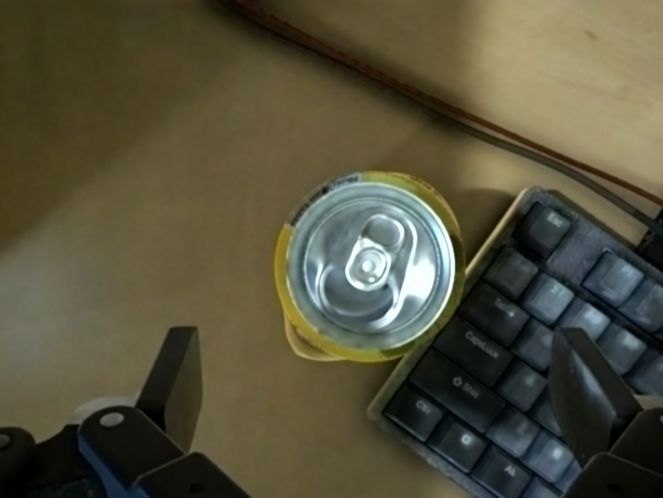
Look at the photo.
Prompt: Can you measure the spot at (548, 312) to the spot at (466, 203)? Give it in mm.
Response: Roughly 69 mm.

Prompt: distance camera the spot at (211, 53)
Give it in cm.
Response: About 34.4 cm.

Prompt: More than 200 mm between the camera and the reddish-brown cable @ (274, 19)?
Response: yes

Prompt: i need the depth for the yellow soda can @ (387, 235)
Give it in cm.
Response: About 22.3 cm from the camera.

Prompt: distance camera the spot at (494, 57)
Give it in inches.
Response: It's 13.5 in away.

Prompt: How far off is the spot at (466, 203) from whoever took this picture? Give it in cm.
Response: It's 34.0 cm away.

